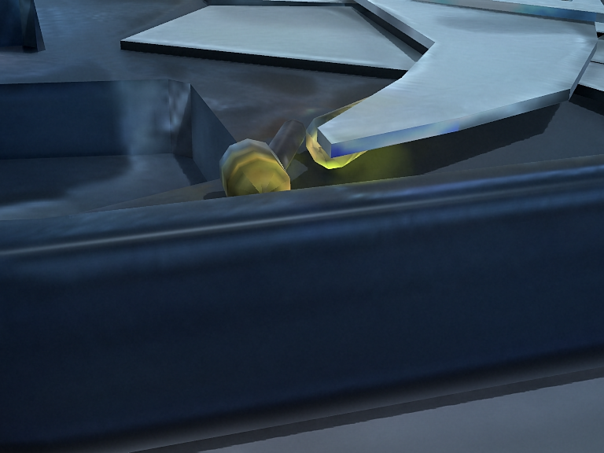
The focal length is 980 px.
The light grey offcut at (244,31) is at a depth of 0.31 m.
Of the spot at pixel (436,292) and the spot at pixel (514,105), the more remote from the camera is the spot at pixel (514,105).
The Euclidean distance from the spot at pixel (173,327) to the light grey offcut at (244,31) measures 0.16 m.
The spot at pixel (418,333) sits 0.19 m from the camera.
